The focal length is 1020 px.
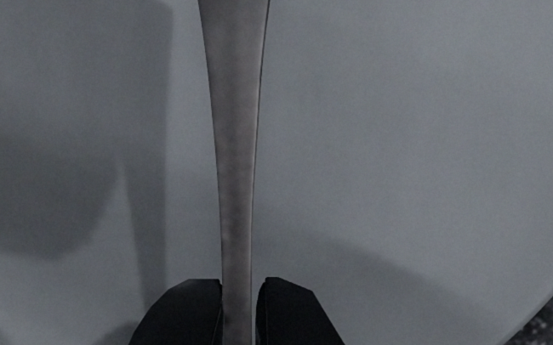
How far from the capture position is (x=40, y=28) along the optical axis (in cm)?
24.8

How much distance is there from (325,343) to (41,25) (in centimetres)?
11.3

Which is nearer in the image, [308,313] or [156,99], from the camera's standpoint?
[308,313]

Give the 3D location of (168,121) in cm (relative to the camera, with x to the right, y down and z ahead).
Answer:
(-2.7, -1.3, 25.3)

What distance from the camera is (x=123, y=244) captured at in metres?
0.26

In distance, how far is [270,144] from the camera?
25.4cm

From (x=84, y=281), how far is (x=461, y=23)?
0.375 ft

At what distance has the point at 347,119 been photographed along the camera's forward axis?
0.25 m

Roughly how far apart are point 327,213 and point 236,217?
0.06m

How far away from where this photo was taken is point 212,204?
257mm

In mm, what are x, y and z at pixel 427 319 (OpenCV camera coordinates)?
(38, 37, 256)

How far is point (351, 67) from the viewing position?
0.25 meters

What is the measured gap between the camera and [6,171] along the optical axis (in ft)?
0.83

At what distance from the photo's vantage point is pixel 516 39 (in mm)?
246

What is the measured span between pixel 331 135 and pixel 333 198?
1.6 cm

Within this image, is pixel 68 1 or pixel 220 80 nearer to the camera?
pixel 220 80
